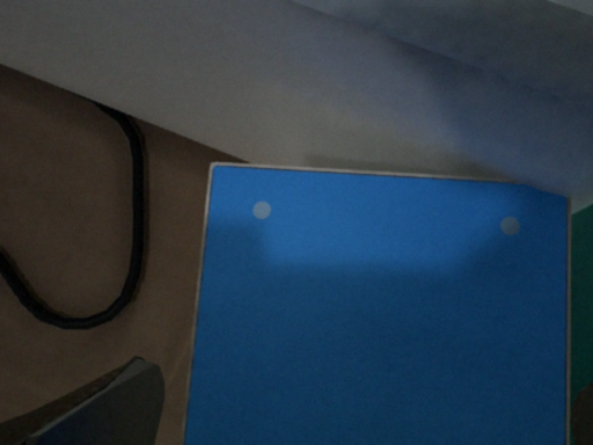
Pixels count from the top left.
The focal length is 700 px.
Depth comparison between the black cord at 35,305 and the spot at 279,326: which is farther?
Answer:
the black cord at 35,305
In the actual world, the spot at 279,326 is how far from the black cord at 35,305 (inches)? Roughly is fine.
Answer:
5 in
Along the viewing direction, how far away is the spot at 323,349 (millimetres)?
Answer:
126 mm
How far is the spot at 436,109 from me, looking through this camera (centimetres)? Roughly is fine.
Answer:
11 cm
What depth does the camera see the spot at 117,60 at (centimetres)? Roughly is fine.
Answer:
17 cm
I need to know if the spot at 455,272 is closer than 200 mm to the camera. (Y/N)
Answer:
Y
